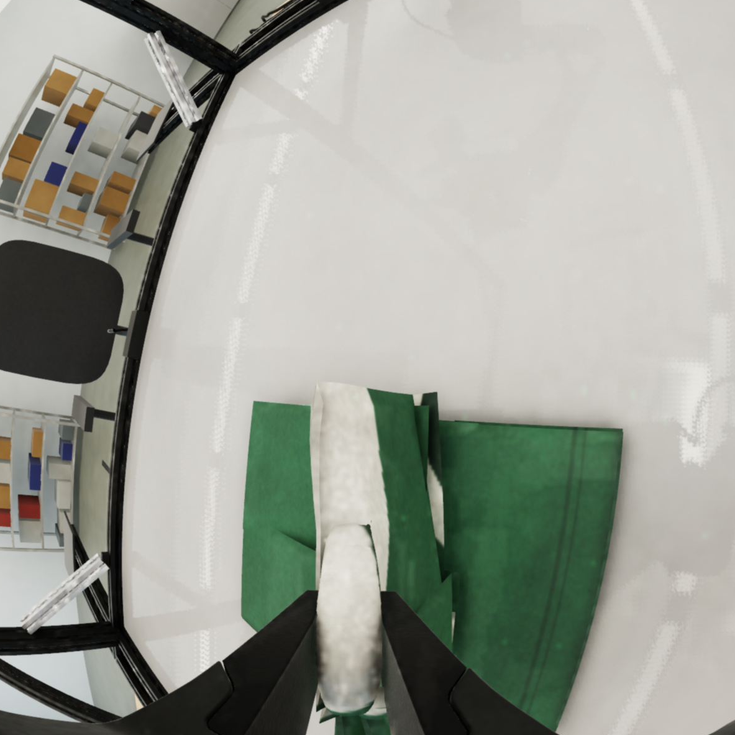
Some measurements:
Along the camera's viewing axis, the spot at pixel (348, 493) is 9.7 cm out.
Measured from the camera, the spot at pixel (33, 298) is 101.8 cm away.
Of the two, the spot at pixel (503, 504) and the spot at pixel (299, 432), the one nearest the camera is the spot at pixel (503, 504).
